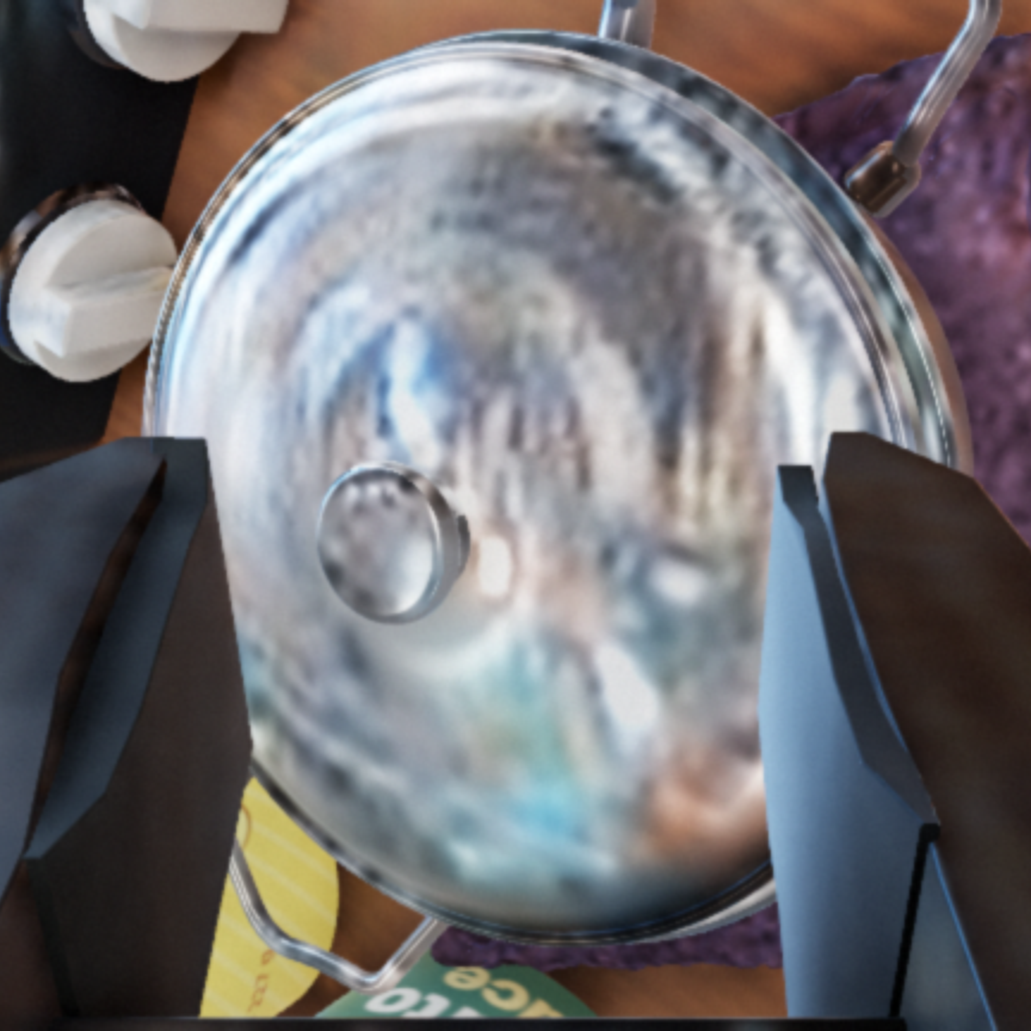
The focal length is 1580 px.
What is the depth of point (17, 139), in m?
0.219
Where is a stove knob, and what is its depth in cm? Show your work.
Location: (94, 330)
Edges: (61, 376), (119, 200)
Apparent span = √((119 − 61)² + (376 − 200)²) = 185 px
Actual span ≈ 2.8 cm
Depth = focal length × actual span / apparent span = 1580 × 2.8 / 185 = 23.9 cm
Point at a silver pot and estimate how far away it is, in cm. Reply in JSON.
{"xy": [869, 263], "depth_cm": 14.6}
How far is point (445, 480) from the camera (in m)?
0.159
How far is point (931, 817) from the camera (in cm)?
6.4
